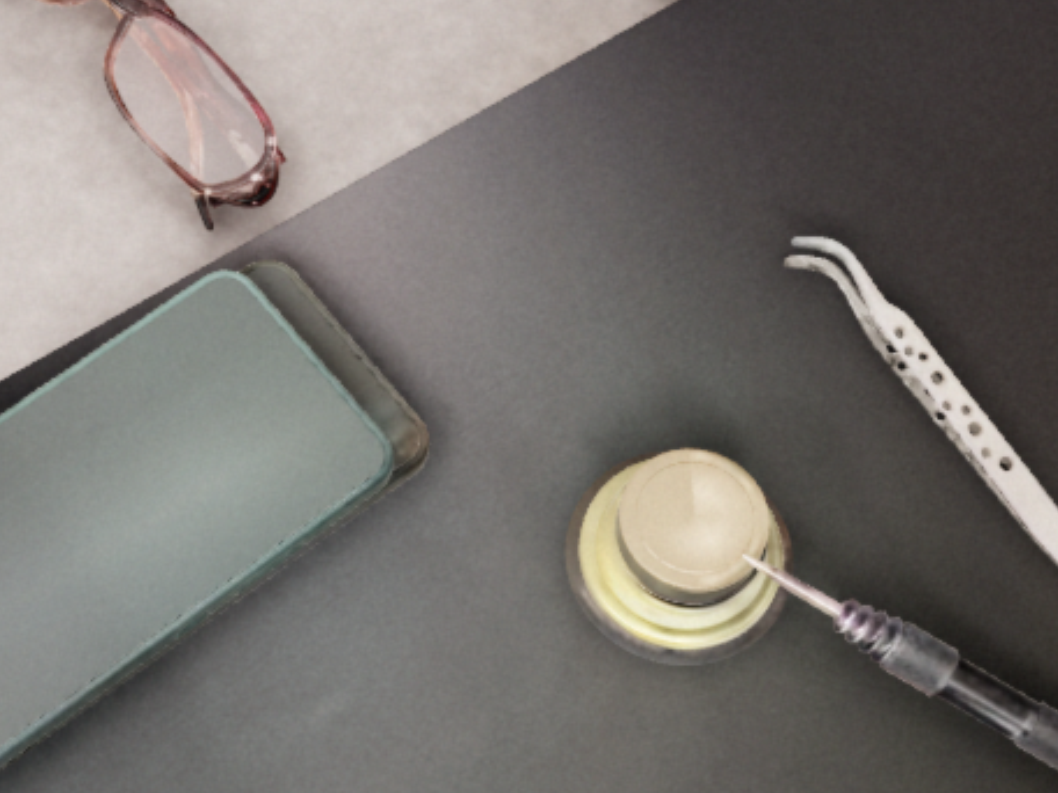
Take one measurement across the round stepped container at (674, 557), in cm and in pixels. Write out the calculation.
Actual size ≈ 6.3 cm
Edge pixels: (566, 557), (793, 557)
Apparent size = 793 - 566 = 227 px
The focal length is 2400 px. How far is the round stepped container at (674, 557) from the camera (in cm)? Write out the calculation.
Distance = focal length · actual size / apparent size = 2400 · 6.3 / 227 = 66.6 cm
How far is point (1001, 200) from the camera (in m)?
0.714
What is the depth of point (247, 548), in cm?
63.8
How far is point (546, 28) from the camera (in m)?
0.735
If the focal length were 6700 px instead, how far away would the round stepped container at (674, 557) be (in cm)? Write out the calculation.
Distance = focal length · actual size / apparent size = 6700 · 6.3 / 227 = 185.9 cm
